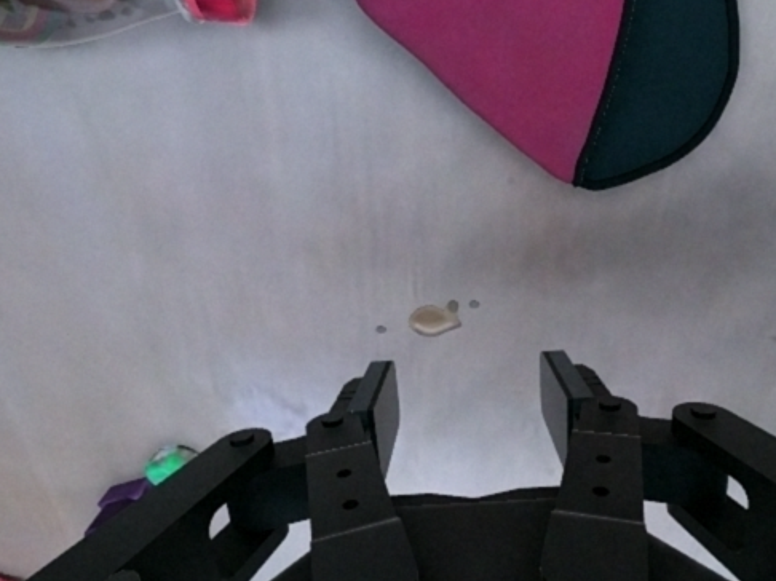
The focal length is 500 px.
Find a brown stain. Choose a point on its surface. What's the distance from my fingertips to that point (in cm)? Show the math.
Where the fingertips would meet: pixel (469, 391), depth ≈ 15.4 cm
Brown stain: pixel (435, 323), depth ≈ 28.5 cm
Ahead = object depth - fingertip depth = 28.5 - 15.4 = 13.1 cm
Right of the fingertips ≈ -1.6 cm
Down from the fingertips ≈ -2.0 cm
Straight-line distance = √(ahead² + right² + down²) = √(13.1² + (-1.6)² + (-2.0)²) = 13.3 cm
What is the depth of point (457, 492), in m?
0.35
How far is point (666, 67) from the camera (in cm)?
22.1
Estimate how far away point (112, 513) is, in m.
0.32
